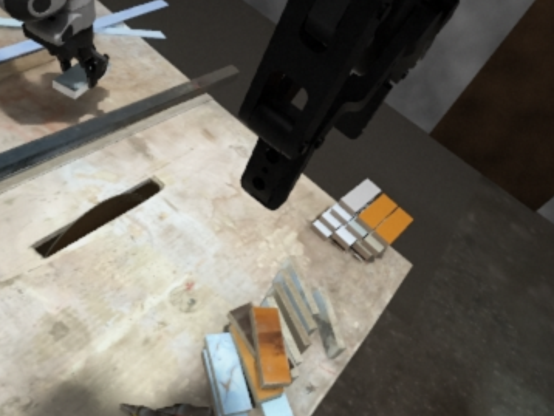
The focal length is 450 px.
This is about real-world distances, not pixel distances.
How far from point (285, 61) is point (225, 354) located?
0.71m

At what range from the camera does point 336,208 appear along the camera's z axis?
1.14 m

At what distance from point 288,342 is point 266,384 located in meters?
0.13

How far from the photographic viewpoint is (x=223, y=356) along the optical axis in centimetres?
78.0

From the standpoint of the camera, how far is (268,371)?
0.73 metres

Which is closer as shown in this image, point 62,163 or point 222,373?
point 222,373

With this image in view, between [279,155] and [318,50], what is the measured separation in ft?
0.16

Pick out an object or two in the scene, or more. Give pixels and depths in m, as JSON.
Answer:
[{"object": "orange block", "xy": [392, 229], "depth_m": 1.132}]

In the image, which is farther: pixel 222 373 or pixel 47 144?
pixel 47 144

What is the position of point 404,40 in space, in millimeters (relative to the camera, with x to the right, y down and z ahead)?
(46, -58, 170)

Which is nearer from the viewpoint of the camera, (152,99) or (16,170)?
(16,170)

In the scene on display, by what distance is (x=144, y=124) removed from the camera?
1.16 m

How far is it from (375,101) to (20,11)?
0.71m

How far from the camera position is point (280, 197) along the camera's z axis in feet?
0.66

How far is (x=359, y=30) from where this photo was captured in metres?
0.13

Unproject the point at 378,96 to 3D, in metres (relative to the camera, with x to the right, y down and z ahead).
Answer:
(0.055, -0.059, 0.256)

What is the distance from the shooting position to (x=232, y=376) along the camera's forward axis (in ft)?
2.50

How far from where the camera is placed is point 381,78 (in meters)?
0.17
